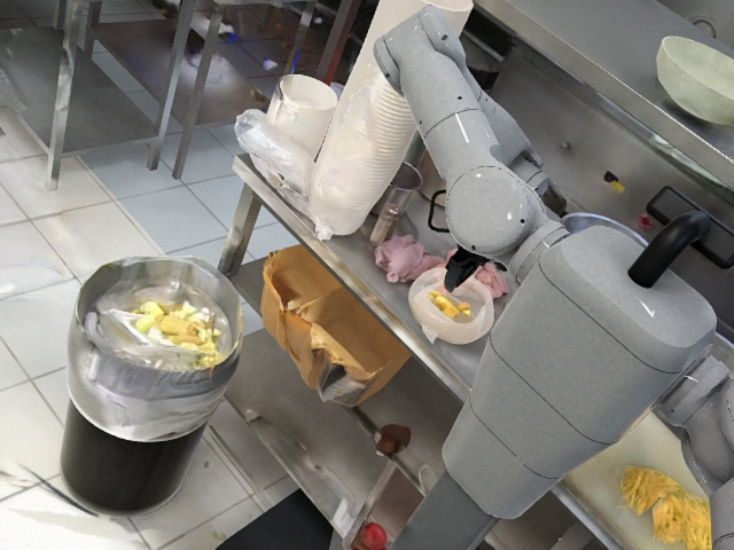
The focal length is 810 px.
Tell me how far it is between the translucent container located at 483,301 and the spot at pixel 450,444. Approximately 1.5ft.
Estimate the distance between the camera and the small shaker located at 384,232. It's about 5.4ft away.
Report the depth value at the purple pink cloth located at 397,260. Approximately 5.3ft.
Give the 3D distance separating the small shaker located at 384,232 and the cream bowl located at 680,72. roughly 2.1ft
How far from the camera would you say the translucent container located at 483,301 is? Roughly 5.2ft from the viewpoint.
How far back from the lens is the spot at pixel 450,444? Maybe 3.8ft.
